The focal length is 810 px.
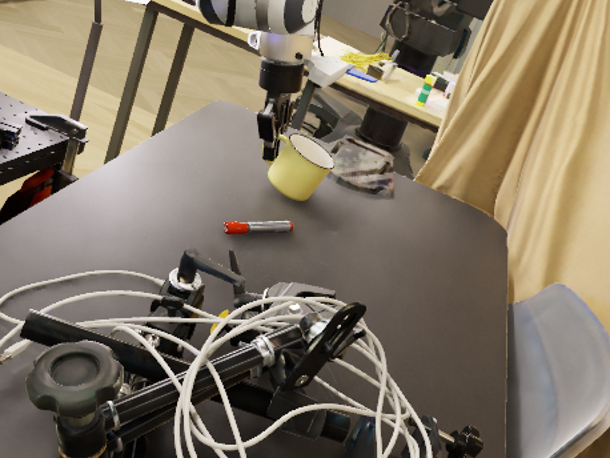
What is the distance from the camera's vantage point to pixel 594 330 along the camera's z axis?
1253 millimetres

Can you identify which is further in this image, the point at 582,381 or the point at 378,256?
the point at 378,256

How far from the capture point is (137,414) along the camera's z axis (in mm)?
676

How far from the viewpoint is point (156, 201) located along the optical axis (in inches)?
48.51

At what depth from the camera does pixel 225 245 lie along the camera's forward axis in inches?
46.70

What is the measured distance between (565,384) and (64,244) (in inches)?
30.15

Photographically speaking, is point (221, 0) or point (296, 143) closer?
point (221, 0)

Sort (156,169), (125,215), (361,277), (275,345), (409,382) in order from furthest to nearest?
(156,169)
(361,277)
(125,215)
(409,382)
(275,345)

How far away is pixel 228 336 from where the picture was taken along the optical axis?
72.7cm

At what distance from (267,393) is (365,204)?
31.12 inches

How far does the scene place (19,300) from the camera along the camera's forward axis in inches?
35.44

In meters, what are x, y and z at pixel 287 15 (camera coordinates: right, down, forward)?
(-0.027, -0.321, 1.210)

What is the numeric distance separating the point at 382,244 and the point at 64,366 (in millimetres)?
831

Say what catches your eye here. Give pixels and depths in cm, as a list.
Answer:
- white usb cables (228,409): 67.5 cm
- white usb cable (204,430): 66.2 cm
- yellow mug (291,164): 138.1 cm
- black mounting equipment (180,282): 85.3 cm

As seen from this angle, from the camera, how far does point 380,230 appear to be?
1440mm

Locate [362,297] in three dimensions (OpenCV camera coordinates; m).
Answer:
(0.086, 0.102, 1.195)

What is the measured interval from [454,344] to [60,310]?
1.845 ft

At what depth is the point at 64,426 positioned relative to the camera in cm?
64.2
